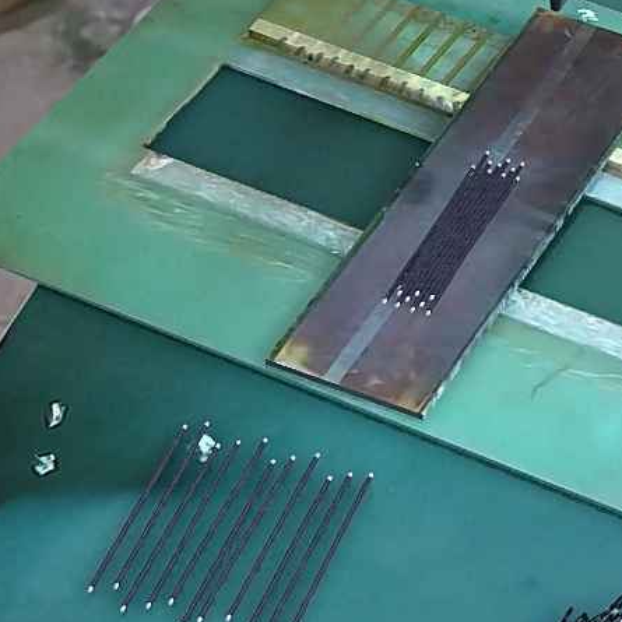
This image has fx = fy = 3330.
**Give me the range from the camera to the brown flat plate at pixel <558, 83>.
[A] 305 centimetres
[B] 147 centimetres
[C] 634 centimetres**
[B]

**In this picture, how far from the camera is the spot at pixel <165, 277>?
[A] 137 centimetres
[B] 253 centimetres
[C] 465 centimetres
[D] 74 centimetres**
[A]

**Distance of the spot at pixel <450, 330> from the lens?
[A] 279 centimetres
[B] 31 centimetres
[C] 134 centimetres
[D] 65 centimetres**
[C]

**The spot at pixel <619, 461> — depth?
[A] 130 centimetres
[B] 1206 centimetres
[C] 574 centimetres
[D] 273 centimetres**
[A]

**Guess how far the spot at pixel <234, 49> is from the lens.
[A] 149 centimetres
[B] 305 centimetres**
[A]

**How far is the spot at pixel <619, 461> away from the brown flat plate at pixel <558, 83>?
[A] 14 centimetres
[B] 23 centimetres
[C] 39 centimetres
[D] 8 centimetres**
[B]

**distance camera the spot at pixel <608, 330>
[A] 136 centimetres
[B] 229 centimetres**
[A]

